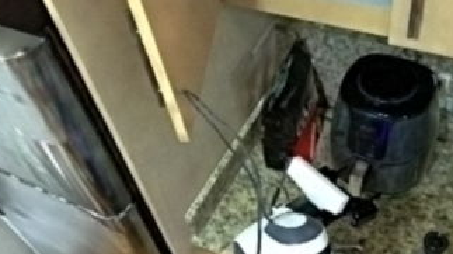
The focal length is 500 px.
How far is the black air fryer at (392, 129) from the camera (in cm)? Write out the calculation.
Real size ≈ 27.2 cm
Edges: (332, 119), (435, 136)
Size in the image = √((435 - 332)² + (136 - 119)²) = 104 px
Depth = focal length × real size / size in the image = 500 × 27.2 / 104 = 130.8 cm
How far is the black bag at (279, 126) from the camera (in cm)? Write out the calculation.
Real size ≈ 35.5 cm
Edges: (265, 165), (307, 56)
Size in the image = √((307 - 265)² + (165 - 56)²) = 117 px
Depth = focal length × real size / size in the image = 500 × 35.5 / 117 = 151.7 cm
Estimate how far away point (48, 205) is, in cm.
130.2
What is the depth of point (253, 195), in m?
1.500
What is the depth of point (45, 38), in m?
0.791
